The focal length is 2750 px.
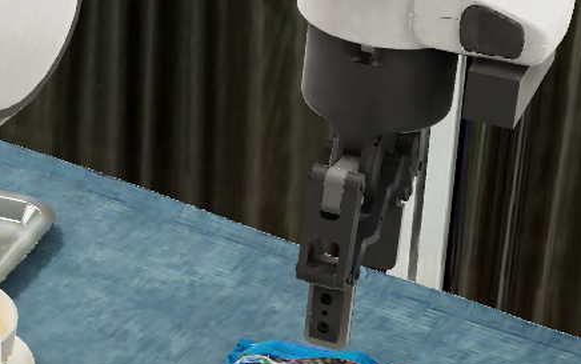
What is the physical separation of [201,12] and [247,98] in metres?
0.076

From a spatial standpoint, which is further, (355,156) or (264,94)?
(264,94)

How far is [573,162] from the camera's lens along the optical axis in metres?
2.034

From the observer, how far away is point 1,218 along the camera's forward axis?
6.680 ft

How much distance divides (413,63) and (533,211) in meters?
0.769

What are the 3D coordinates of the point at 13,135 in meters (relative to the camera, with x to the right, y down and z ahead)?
(-0.225, -0.038, 2.242)

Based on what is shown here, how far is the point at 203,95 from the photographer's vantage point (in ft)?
7.083

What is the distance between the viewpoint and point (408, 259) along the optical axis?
2.130m

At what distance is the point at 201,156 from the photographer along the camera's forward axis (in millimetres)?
2182

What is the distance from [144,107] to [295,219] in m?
0.149

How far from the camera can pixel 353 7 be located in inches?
51.00

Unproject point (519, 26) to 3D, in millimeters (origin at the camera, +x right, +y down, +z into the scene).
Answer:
(107, -73, 1286)

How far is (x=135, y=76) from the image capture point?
2176 mm

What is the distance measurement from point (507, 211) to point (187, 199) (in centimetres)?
27.5

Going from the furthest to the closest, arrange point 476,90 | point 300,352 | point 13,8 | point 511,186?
1. point 511,186
2. point 300,352
3. point 476,90
4. point 13,8

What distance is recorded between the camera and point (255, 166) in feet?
7.103

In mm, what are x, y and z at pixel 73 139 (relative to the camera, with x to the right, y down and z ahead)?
(-175, -34, 2221)

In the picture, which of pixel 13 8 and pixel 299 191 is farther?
pixel 299 191

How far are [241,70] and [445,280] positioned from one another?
227 millimetres

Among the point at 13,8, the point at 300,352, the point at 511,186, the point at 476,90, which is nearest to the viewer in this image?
the point at 13,8

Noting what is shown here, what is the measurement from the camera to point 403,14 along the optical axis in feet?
4.240

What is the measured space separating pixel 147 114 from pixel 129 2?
0.094 meters

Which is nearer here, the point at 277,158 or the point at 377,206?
the point at 377,206
